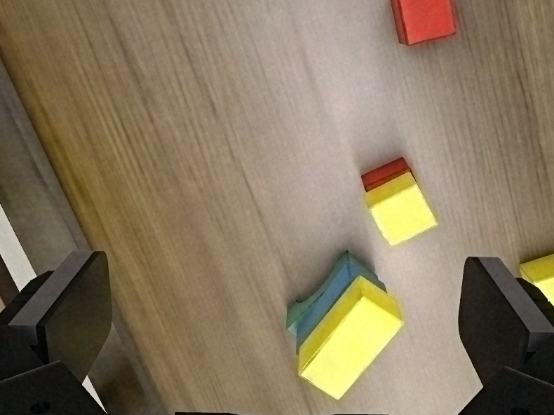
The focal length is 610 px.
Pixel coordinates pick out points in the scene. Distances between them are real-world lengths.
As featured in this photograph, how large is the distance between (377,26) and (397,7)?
2.7cm

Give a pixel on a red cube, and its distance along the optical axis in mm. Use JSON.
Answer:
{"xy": [427, 3], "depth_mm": 335}

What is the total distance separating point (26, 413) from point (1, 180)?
0.368 m

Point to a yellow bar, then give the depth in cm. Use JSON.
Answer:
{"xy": [350, 324], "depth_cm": 33.2}

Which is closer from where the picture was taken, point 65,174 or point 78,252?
point 78,252

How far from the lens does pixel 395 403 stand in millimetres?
447

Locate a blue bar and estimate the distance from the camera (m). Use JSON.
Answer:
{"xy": [346, 282], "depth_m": 0.362}

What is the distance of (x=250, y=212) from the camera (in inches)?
16.09

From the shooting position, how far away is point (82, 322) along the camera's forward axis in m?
0.130

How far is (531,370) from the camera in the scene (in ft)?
0.312

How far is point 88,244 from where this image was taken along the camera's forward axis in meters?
0.424

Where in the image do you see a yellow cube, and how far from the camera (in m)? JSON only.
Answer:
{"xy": [390, 209], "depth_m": 0.342}

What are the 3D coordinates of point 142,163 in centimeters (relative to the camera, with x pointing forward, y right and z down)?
(40.2, -8.8, -2.9)

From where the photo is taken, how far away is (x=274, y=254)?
417 mm

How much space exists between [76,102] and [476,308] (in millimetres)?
323

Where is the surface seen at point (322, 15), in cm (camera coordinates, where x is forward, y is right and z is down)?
(36.8, 2.8, -11.7)

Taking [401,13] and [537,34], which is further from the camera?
[537,34]

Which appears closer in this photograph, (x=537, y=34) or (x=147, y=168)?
(x=537, y=34)

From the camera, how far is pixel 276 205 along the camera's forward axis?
0.406 meters

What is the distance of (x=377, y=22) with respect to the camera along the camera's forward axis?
0.368 m

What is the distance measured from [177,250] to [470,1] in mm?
248
